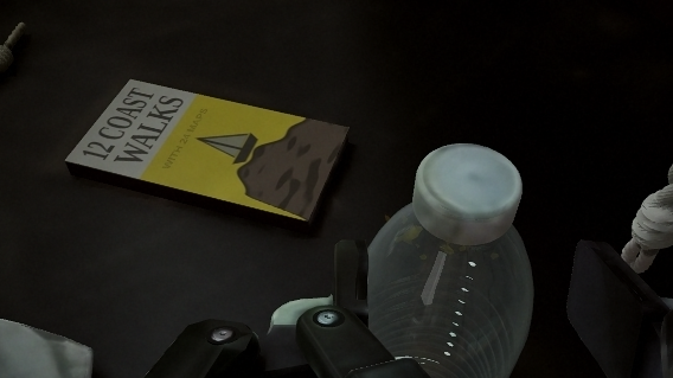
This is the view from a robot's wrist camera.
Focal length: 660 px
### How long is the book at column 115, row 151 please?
6.9 in, roughly.

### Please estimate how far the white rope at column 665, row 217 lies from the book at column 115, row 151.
They're about 13.9 in apart.

